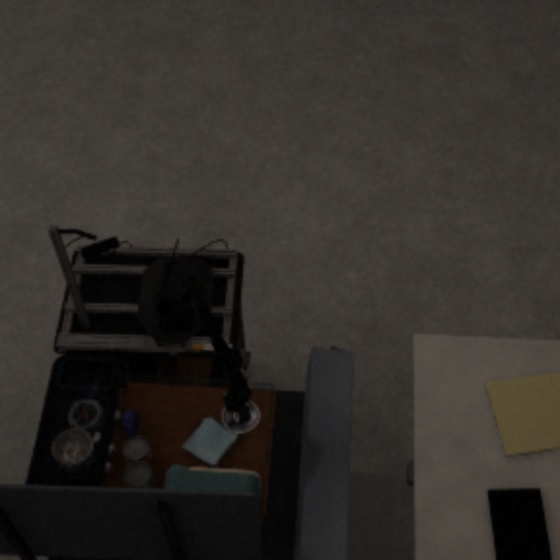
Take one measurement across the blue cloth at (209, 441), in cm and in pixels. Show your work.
Actual span ≈ 10.0 cm
Edge pixels: (198, 458), (221, 425)
Span in pixels = sqrt((221 - 198)^2 + (458 - 425)^2) = 40 px
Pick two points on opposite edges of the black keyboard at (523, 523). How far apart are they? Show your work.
Actual span ≈ 13.1 cm
Edge pixels: (492, 528), (546, 521)
Span in pixels = sqrt((546 - 492)^2 + (528 - 521)^2) = 54 px
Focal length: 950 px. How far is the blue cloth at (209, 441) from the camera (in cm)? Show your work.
Depth = focal length * actual span / span in pixels = 950 * 10.0 / 40 = 237.5 cm
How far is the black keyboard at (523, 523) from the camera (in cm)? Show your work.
Depth = focal length * actual span / span in pixels = 950 * 13.1 / 54 = 230.5 cm
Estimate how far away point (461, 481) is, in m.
2.34
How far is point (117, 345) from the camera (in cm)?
256.6
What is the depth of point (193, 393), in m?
2.48
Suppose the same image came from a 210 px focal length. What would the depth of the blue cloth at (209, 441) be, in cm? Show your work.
Depth = focal length * actual span / span in pixels = 210 * 10.0 / 40 = 52.5 cm
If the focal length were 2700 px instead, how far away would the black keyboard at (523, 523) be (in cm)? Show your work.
Depth = focal length * actual span / span in pixels = 2700 * 13.1 / 54 = 655.0 cm
